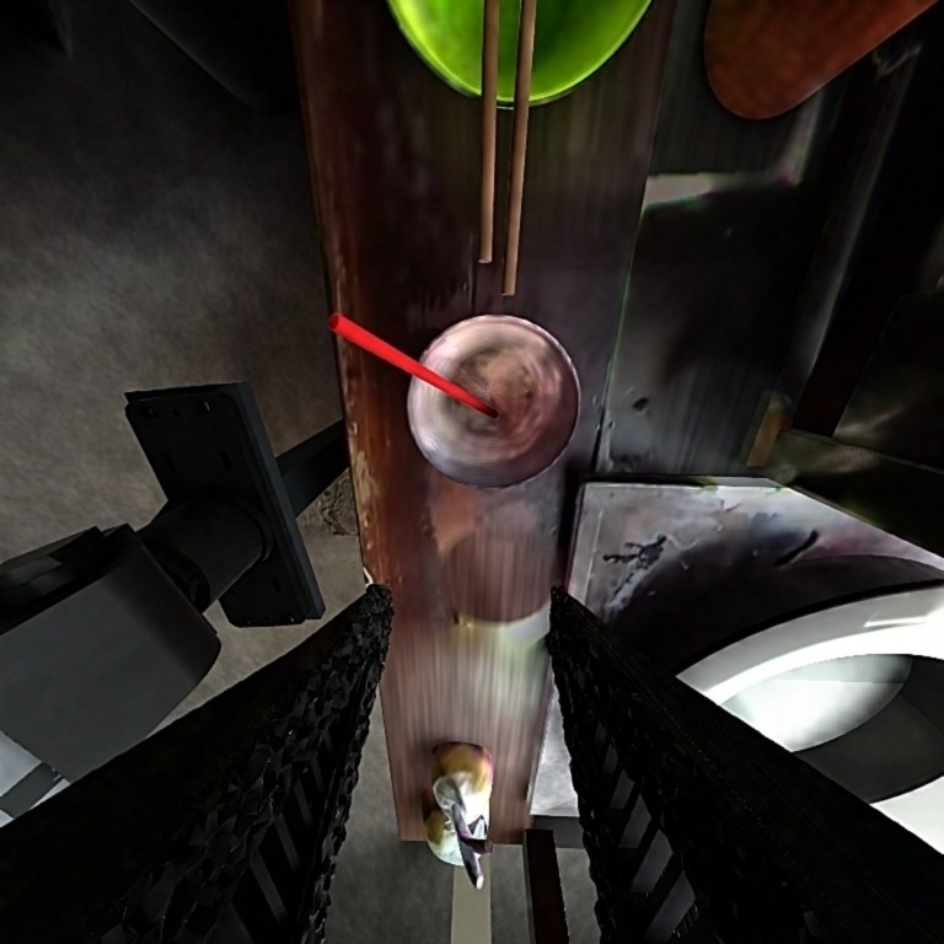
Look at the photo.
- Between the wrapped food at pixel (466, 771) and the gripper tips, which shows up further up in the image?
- The gripper tips
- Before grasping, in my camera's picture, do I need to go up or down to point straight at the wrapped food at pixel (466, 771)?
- Down
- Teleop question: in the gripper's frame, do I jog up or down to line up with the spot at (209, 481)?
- Down
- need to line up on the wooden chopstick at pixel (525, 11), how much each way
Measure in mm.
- Right by 20 mm; up by 188 mm
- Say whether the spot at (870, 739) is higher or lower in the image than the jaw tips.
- Lower
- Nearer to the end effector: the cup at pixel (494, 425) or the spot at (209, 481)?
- The cup at pixel (494, 425)
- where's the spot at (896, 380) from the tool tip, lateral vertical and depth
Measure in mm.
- Right by 232 mm; up by 52 mm; forward by 109 mm
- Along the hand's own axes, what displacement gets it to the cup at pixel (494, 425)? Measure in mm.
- Right by 17 mm; up by 14 mm; forward by 160 mm
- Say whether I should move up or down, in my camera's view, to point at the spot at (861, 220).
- Up
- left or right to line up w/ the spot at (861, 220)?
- Right
